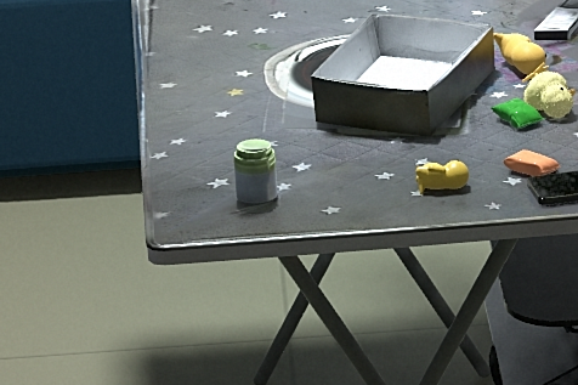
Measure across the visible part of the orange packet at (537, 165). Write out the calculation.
Physical size ≈ 6.8 cm
Edge pixels: (507, 157), (556, 170)
Size in the image = √((556 - 507)² + (170 - 157)²) = 51 px
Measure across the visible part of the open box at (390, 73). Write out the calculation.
Physical size ≈ 24.5 cm
Edge pixels: (320, 66), (481, 82)
Size in the image = √((481 - 320)² + (82 - 66)²) = 162 px
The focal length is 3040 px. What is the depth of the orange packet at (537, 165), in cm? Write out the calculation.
Depth = focal length × physical size / size in the image = 3040 × 6.8 / 51 = 405.3 cm
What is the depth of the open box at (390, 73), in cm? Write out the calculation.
Depth = focal length × physical size / size in the image = 3040 × 24.5 / 162 = 459.8 cm
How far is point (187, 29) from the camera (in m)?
4.710
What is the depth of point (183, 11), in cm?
478.4
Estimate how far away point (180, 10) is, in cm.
479.0
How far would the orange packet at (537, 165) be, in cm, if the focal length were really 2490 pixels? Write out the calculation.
Depth = focal length × physical size / size in the image = 2490 × 6.8 / 51 = 332.0 cm
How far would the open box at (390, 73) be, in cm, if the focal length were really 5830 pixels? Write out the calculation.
Depth = focal length × physical size / size in the image = 5830 × 24.5 / 162 = 881.7 cm
